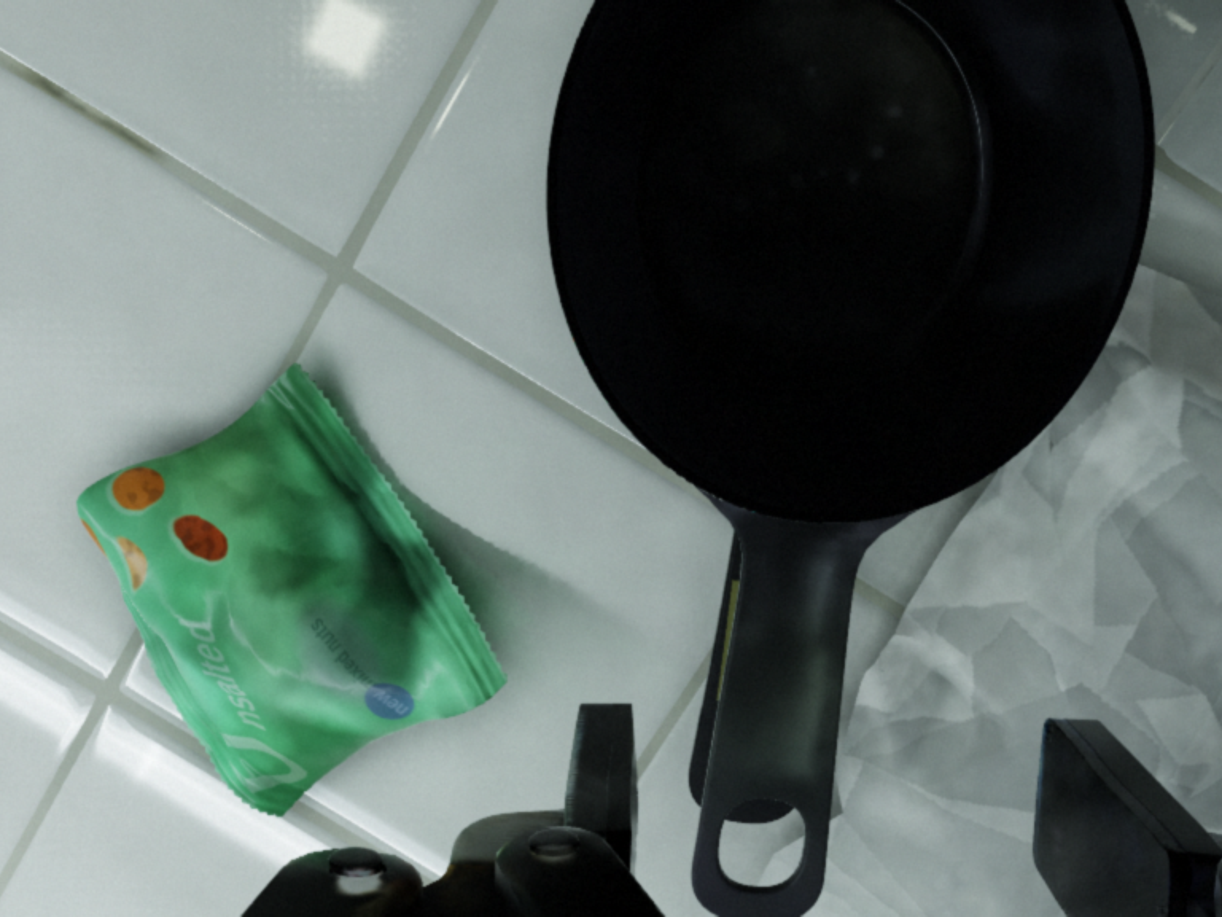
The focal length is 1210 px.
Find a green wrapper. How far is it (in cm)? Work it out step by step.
Pixel: (218, 534)
Opposite edges: (194, 444), (373, 741)
Size in the image = sqrt((373 - 194)**2 + (741 - 444)**2) = 347 px
Physical size ~ 7.3 cm
Distance from the camera = focal length * physical size / size in the image = 1210 * 7.3 / 347 = 25.5 cm
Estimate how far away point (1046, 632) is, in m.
0.226
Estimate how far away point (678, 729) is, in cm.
26.6
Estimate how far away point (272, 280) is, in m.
0.256
